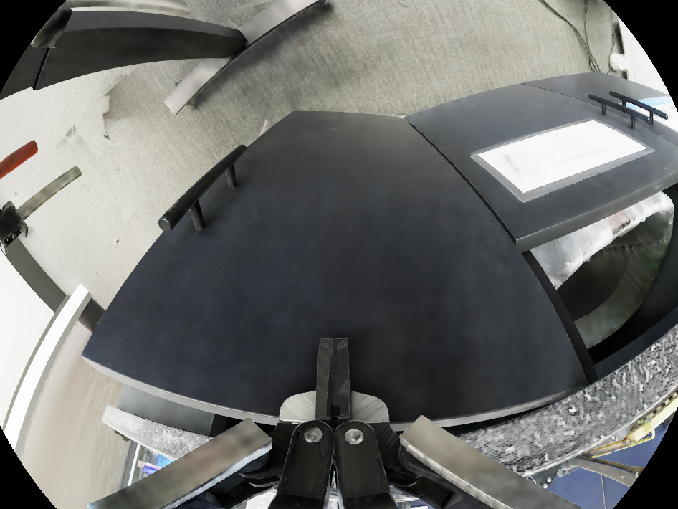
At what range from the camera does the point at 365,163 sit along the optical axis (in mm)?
308

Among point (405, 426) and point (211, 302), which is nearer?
point (405, 426)

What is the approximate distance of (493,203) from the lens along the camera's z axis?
24.0 cm

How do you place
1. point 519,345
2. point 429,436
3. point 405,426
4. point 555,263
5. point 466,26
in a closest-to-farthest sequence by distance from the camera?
point 429,436
point 405,426
point 519,345
point 555,263
point 466,26

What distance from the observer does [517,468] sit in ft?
0.248

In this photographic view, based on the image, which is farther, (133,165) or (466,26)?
(133,165)

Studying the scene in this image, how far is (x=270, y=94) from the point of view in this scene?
689 mm

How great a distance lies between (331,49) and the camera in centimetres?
59.8

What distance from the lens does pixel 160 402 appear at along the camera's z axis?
248 mm

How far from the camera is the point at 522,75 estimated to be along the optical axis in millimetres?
567

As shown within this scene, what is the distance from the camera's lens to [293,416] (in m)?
0.068

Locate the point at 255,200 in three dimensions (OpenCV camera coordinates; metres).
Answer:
(-0.076, -0.049, 0.223)

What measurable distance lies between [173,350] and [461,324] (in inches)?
6.08

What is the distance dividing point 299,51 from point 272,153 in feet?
1.795

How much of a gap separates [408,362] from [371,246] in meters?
0.087

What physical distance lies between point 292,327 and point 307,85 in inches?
30.98

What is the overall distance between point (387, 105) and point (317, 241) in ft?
2.362

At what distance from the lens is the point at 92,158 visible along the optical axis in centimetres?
76.4

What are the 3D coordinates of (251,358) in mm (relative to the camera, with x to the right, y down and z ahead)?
(-41, 48, 109)

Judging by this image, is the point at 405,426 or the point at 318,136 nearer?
the point at 405,426

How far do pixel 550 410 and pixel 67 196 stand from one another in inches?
76.62

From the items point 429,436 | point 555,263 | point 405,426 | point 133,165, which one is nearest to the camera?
point 429,436

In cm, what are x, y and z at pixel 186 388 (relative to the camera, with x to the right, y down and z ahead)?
(-6.9, 6.1, 9.2)
